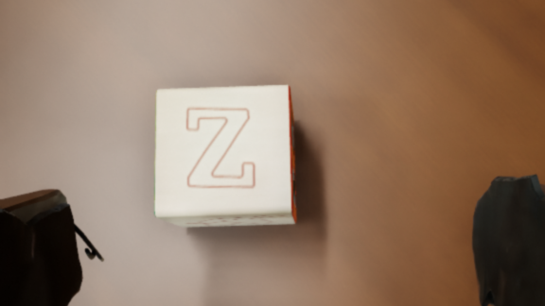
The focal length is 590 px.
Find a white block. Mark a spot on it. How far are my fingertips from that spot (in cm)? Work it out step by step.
Where the fingertips would meet: at (279, 216), depth ≈ 10.0 cm
White block: at (222, 159), depth ≈ 13.1 cm
Forward = object depth - fingertip depth = 13.1 - 10.0 = 3.1 cm
Right of the fingertips ≈ -1.4 cm
Down from the fingertips ≈ -1.0 cm
Distance = √(forward² + right² + down²) = √(3.1² + (-1.4)² + (-1.0)²) = 3.5 cm
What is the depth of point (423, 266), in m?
0.16
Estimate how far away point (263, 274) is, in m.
0.16
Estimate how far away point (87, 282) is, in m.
0.16
